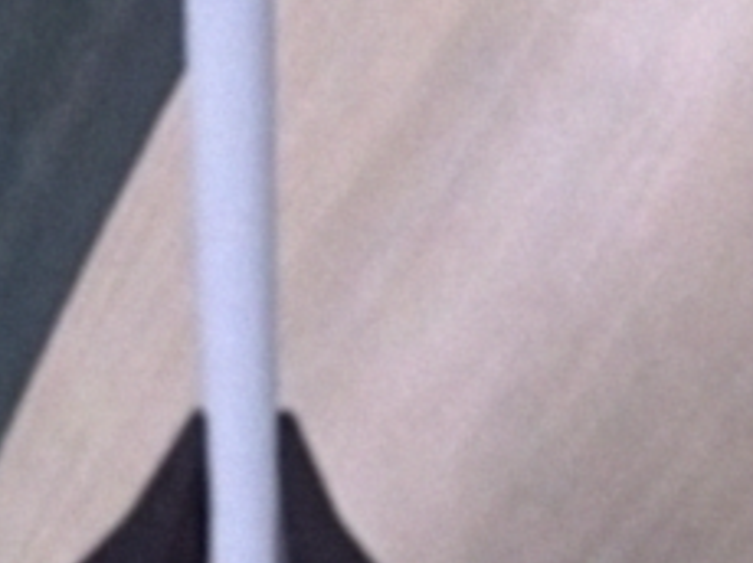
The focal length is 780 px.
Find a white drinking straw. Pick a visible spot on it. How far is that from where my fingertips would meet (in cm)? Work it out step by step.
Where the fingertips would meet: at (244, 432), depth ≈ 13.0 cm
White drinking straw: at (240, 427), depth ≈ 11.9 cm
Ahead = object depth − fingertip depth = 11.9 − 13.0 = -1.1 cm
Right of the fingertips ≈ 0.0 cm
Down from the fingertips ≈ -0.3 cm
Total distance = √(ahead² + right² + down²) = √((-1.1)² + 0.0² + (-0.3)²) = 1.1 cm
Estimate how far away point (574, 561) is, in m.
0.23
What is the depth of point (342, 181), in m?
0.28
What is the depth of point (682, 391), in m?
0.22
